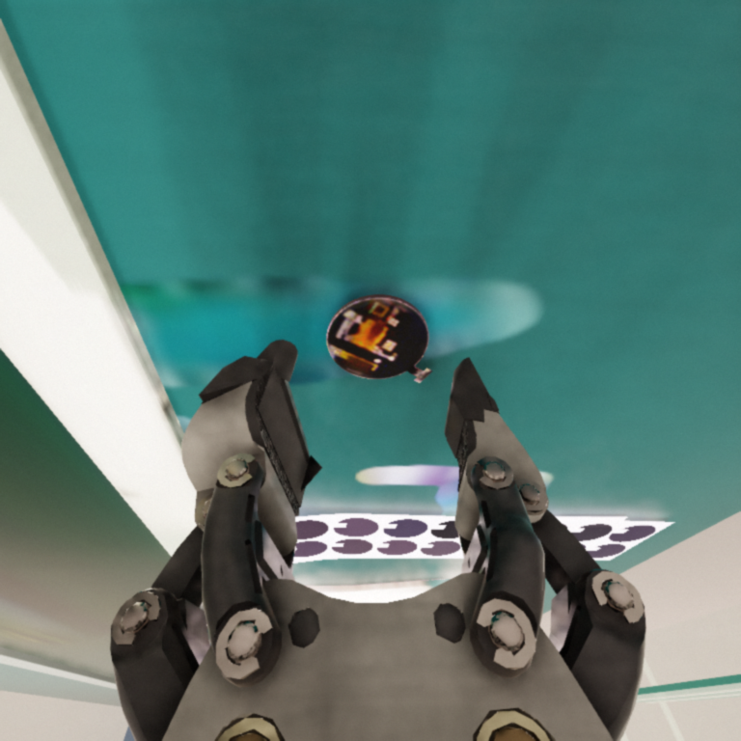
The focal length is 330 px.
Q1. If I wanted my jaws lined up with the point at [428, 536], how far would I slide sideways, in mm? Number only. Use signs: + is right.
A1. 50

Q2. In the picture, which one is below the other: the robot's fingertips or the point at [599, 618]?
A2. the point at [599, 618]

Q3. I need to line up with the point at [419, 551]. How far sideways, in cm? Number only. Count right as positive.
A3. 4.5

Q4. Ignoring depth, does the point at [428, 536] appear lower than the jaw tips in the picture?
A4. yes

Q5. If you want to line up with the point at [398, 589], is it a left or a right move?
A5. right

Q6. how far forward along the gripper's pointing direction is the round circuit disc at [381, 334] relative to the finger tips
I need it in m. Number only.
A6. 0.021

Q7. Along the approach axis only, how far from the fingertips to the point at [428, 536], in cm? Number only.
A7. 2.1

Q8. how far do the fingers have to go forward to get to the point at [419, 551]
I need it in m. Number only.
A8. 0.021

